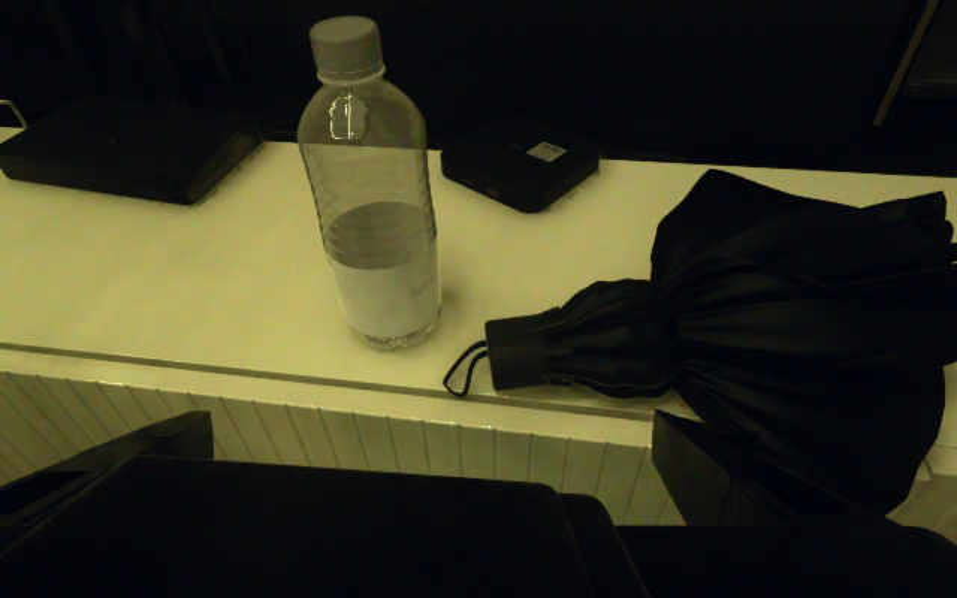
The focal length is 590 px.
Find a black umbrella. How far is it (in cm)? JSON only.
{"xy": [823, 355], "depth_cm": 29.9}
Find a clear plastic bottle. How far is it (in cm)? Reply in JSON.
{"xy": [386, 305], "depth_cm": 34.5}
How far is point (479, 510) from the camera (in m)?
0.029
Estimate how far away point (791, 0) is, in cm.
47.9
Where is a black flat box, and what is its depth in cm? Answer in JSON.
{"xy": [71, 150], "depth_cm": 52.9}
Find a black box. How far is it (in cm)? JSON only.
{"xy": [497, 169], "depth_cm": 50.0}
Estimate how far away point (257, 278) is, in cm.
43.8
